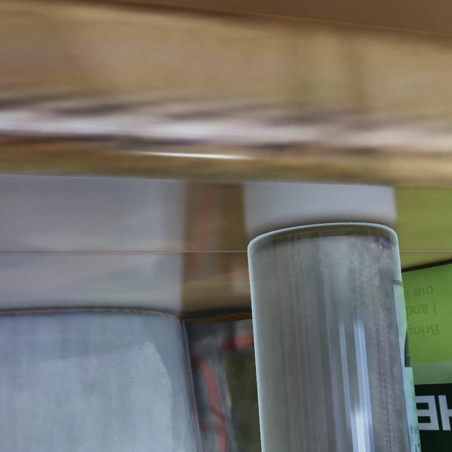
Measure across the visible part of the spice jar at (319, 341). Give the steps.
True size ≈ 4.1 cm
Edge pixels: (254, 346), (408, 335)
Apparent size = √((408 - 254)² + (346 - 335)²) = 154 px
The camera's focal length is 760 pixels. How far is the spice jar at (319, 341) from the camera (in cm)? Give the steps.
Distance = focal length · true size / apparent size = 760 · 4.1 / 154 = 20.2 cm
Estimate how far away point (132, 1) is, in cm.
15.0
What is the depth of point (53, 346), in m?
0.36
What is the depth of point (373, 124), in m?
0.16
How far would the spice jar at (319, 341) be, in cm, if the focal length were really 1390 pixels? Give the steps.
Distance = focal length · true size / apparent size = 1390 · 4.1 / 154 = 37.0 cm
